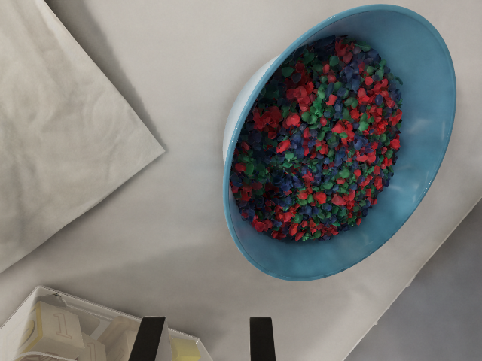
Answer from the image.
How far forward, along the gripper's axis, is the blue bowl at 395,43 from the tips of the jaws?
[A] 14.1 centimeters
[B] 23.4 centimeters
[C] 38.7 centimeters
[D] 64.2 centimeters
[A]

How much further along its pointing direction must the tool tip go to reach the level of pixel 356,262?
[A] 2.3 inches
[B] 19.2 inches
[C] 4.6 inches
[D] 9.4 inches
[C]

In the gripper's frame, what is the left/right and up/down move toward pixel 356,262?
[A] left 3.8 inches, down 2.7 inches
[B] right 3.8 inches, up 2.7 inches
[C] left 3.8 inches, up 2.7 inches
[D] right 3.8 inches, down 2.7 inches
[D]

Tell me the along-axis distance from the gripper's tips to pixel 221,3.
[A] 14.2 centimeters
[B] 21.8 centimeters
[A]

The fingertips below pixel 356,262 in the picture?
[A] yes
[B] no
[A]

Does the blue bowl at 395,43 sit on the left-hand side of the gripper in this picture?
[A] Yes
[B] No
[B]

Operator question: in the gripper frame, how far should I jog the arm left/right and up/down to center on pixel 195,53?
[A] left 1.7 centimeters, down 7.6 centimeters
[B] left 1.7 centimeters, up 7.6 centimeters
[B]

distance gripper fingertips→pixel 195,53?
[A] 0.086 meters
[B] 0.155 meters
[B]

